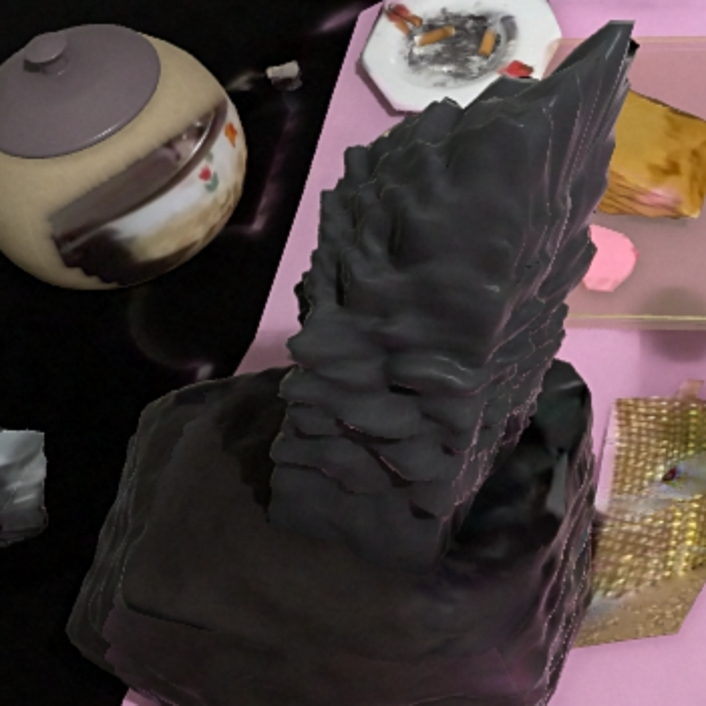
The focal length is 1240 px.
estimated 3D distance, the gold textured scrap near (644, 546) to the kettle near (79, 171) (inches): 15.1
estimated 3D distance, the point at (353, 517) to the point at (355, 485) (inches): 0.8
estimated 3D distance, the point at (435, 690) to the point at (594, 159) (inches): 8.5
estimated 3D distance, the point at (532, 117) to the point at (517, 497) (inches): 7.1
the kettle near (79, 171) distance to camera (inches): 28.9
